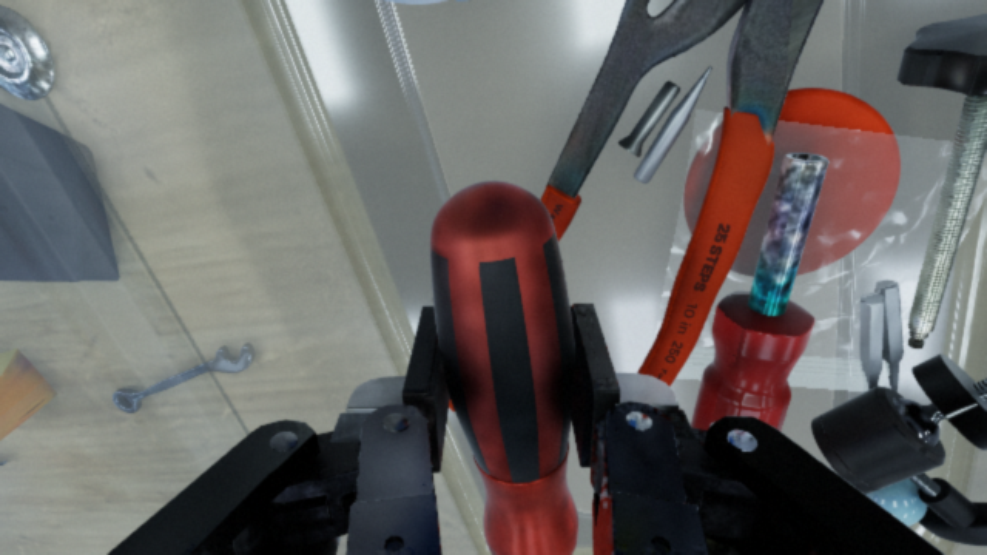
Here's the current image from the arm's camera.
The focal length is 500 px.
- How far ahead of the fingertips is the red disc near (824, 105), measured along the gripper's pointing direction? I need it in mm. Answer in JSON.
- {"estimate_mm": 29}
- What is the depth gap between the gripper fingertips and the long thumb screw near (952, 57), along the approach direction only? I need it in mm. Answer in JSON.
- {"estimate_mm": 9}
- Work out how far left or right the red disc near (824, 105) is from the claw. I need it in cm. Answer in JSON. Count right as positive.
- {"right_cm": 8.7}
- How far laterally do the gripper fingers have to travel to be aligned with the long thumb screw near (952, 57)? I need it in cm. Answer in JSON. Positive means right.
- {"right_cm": 10.1}
